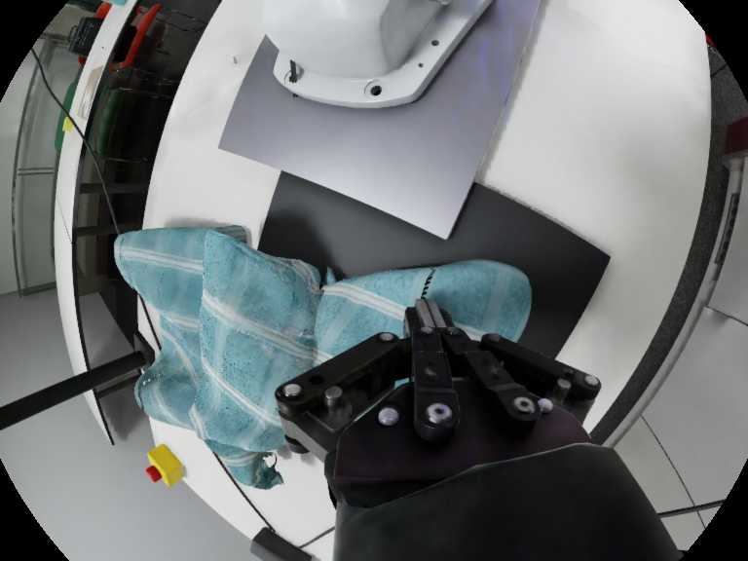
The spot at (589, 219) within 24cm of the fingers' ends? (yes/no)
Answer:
yes
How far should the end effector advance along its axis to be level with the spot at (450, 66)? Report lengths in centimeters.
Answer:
around 4.6cm
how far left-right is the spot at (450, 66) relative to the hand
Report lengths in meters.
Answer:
right 0.025m
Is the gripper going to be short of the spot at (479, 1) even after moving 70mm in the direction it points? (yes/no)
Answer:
no
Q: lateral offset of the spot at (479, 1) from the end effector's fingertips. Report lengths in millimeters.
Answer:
right 48mm
